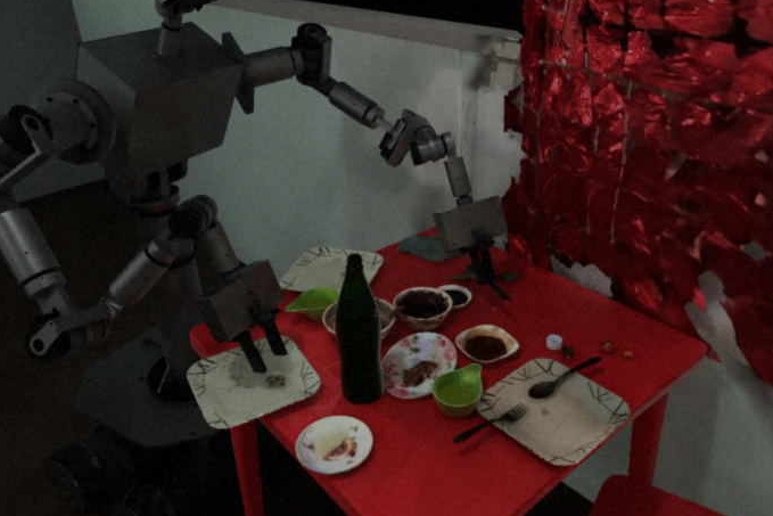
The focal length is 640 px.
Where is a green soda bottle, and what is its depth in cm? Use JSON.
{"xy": [359, 361], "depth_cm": 109.0}
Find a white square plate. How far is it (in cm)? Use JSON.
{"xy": [554, 423], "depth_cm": 108.5}
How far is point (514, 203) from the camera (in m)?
1.584
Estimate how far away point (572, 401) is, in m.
1.132
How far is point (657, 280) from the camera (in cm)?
132.6
